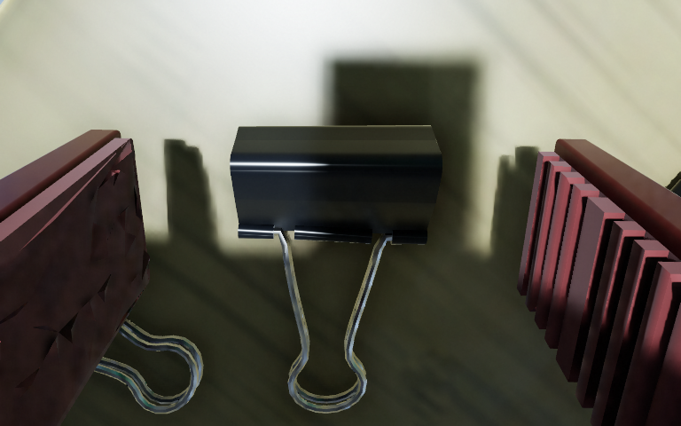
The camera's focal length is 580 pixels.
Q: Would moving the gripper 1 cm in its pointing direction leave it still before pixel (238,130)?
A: yes
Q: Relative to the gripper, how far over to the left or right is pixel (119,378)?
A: 4.1 cm left to line up with pixel (119,378).
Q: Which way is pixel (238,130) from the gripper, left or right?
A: I'm going with left.
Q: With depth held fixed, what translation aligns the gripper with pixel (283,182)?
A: It needs 0.9 cm left and 0.0 cm up.
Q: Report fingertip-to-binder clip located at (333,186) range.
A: 1.3 cm from the fingertips.
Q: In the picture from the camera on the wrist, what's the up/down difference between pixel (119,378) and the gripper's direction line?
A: 4.0 cm down in the tool frame.
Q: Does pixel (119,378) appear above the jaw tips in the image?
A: No.
